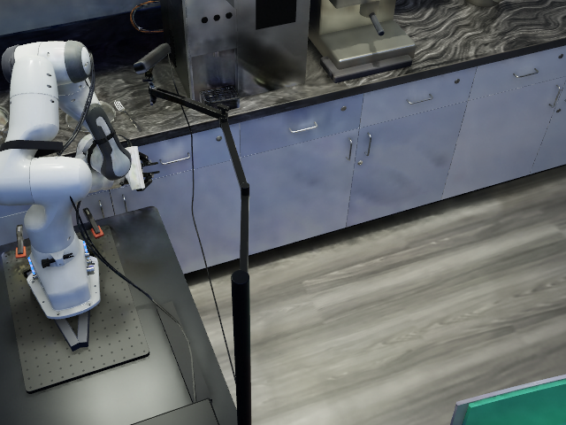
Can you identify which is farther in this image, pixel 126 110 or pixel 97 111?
pixel 126 110

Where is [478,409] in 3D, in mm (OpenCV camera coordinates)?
(496, 501, 1797)

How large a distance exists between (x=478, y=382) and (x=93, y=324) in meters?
1.577

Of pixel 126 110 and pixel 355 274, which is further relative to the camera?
pixel 355 274

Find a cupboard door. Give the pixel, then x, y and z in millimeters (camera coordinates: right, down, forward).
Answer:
(312, 173), at (117, -156, 2779)

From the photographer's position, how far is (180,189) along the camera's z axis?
8.407ft

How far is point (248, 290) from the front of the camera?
125.4cm

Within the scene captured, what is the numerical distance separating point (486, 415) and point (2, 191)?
1.332 metres

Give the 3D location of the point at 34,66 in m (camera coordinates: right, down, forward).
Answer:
(-0.577, -0.338, 1.615)

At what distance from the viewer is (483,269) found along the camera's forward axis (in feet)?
10.134

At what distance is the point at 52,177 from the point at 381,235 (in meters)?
1.912

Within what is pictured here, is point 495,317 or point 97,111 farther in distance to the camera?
point 495,317

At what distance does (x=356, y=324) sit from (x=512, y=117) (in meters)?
1.109

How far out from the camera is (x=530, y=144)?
3.213 m

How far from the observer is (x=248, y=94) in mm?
2472

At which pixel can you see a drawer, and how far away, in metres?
(447, 93), 2.757 metres

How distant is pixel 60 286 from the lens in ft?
5.693

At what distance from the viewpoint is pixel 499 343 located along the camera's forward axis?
283.0cm

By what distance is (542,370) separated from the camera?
2.749 meters
